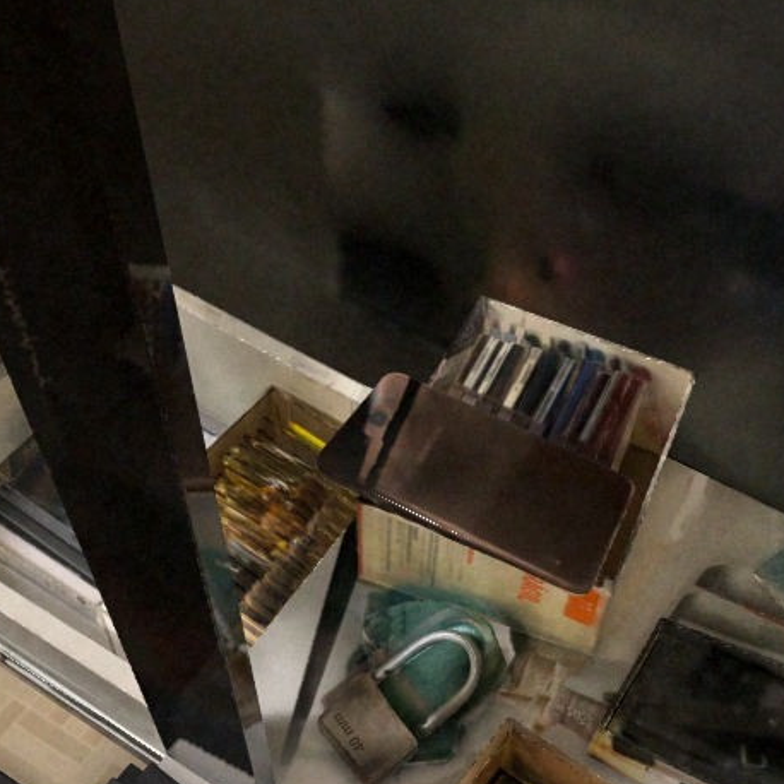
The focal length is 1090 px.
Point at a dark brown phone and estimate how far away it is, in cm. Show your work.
Position in the image: (439, 444)
Opposite edges: (346, 419), (612, 541)
Size in the image = sqrt((612 - 346)^2 + (541 - 419)^2) = 293 px
True size: about 15.1 cm
Distance from the camera = focal length * true size / size in the image = 1090 * 15.1 / 293 = 56.2 cm
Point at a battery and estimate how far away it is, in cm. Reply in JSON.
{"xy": [156, 778], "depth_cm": 53.5}
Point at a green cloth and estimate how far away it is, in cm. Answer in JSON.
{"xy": [427, 673], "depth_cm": 56.8}
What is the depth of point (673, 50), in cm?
91.1
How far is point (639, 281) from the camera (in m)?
1.113
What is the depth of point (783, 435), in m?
1.159
